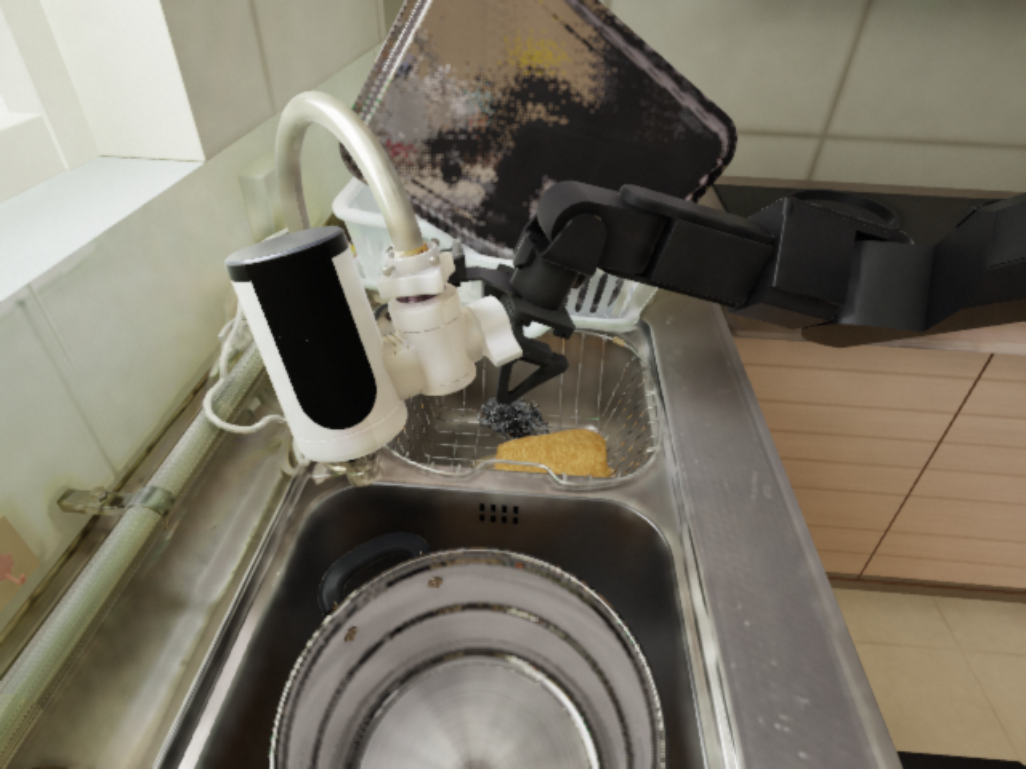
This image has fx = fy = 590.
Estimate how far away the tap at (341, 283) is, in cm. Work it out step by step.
True span ≈ 10.6 cm
Edges: (258, 347), (419, 225)
Span in pixels = sqrt((419 - 258)^2 + (347 - 225)^2) = 202 px
Distance = focal length * true span / span in pixels = 590 * 10.6 / 202 = 31.0 cm
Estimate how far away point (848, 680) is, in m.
0.432
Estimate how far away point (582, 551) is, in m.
0.609
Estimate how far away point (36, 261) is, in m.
0.415
